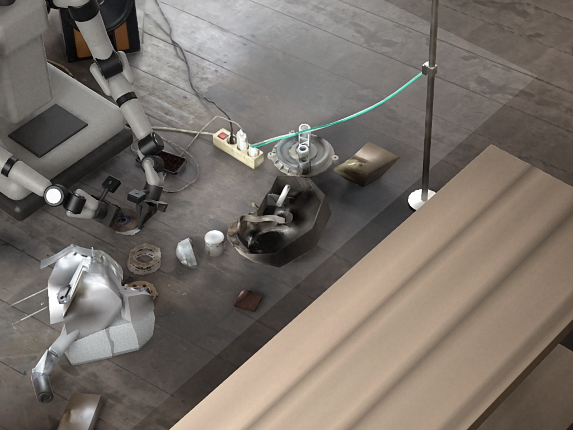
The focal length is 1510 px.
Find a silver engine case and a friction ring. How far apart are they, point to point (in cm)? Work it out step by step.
Silver engine case: at (103, 328), depth ≈ 420.4 cm
Friction ring: at (154, 261), depth ≈ 451.9 cm
Difference in the image plane ≈ 21.0 cm
Depth difference = 451.9 - 420.4 = 31.5 cm
Distance = sqrt(difference in the image plane^2 + depth difference^2) = sqrt(21.0^2 + 31.5^2) = 37.9 cm
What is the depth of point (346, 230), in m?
4.599
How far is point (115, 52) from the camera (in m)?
4.588
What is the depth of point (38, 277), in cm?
449.3
